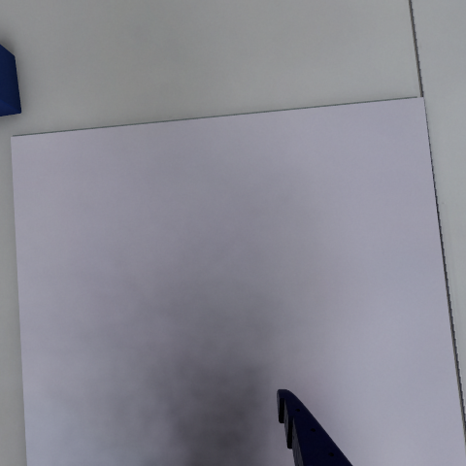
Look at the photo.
[request] Tell me if the spot at (x=66, y=0) is further right than the fingers. (Y/N)
[reply] N.
[request] hmm, the spot at (x=210, y=309)... left of my hand or right?
[reply] Left.
[request] How far away along the pointing direction is the spot at (x=66, y=0) from the gripper fingertips? (in mm)
[reply] Roughly 74 millimeters.
[request] Seen from my wrist camera, is the spot at (x=210, y=309) above or below my line, and how far? (in mm)
[reply] Up by 24 millimeters.
[request] Based on the wrist camera, what up or down move of the end effector aligns it with the spot at (x=66, y=0)? (in mm)
[reply] Up by 177 millimeters.
[request] What's the camera depth reading for the spot at (x=210, y=309)? (in mm)
[reply] Roughly 153 millimeters.
